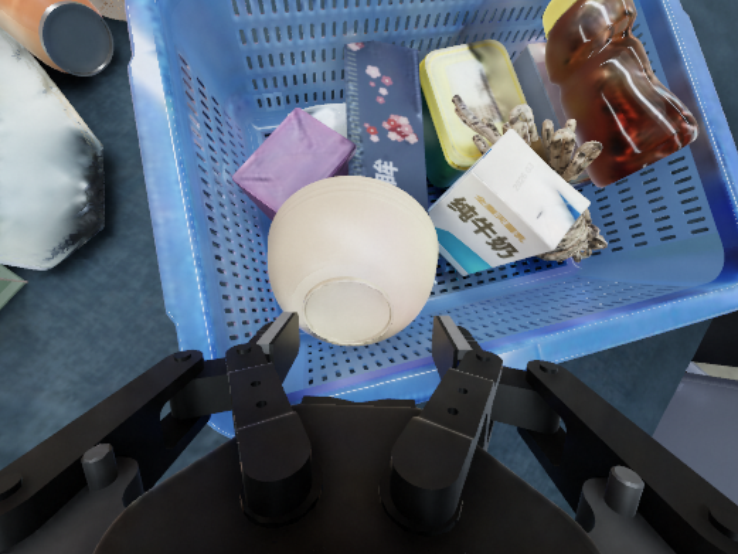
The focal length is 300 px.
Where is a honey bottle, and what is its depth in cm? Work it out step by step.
Position in the image: (599, 47)
Edge pixels: (569, 8), (650, 164)
Span in the image = sqrt((650 - 569)**2 + (164 - 8)**2) = 176 px
Real span ~ 10.7 cm
Distance = focal length * real span / span in the image = 300 * 10.7 / 176 = 18.2 cm
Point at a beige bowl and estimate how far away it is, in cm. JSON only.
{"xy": [356, 227], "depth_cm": 15.4}
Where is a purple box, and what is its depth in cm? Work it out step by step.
Position in the image: (295, 149)
Edge pixels: (259, 208), (332, 129)
Span in the image = sqrt((332 - 259)**2 + (208 - 129)**2) = 108 px
Real span ~ 7.3 cm
Distance = focal length * real span / span in the image = 300 * 7.3 / 108 = 20.3 cm
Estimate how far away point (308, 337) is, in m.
0.243
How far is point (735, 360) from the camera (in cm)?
44.6
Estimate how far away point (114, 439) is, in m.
0.069
